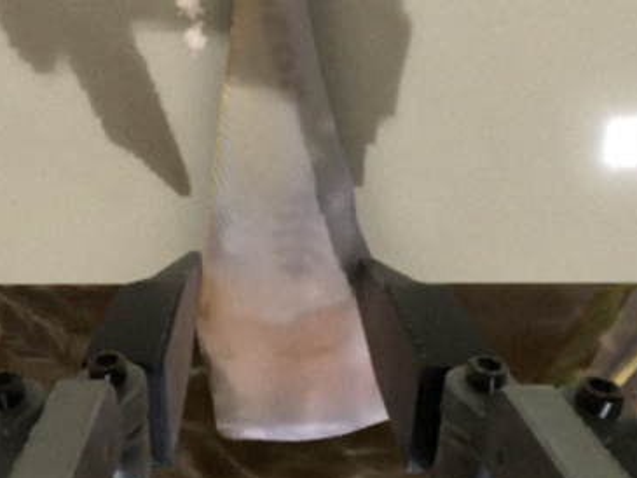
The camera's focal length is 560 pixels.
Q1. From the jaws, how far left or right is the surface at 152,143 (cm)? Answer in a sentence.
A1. The left/right displacement of the surface at 152,143 relative to the tool tip is 3.3 cm to the left.

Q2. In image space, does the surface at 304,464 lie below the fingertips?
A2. Yes.

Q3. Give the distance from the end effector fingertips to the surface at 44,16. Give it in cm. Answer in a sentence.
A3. Measured at the fingertips, my distance to the surface at 44,16 is 8.3 cm.

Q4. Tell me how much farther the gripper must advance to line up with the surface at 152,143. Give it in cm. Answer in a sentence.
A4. Along the tool axis, the surface at 152,143 sits beyond the tool tip by 1.9 cm.

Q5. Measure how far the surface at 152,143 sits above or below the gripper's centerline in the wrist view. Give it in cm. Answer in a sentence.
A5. The tool-frame vertical offset from the gripper line to the surface at 152,143 comes out to 2.6 cm up.

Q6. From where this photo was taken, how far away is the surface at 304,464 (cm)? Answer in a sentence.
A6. The distance between the lens and the surface at 304,464 is 21.5 cm.

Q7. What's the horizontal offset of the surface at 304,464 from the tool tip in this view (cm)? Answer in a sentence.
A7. Measured sideways from the fingers, the position of the surface at 304,464 is 1.4 cm to the right.

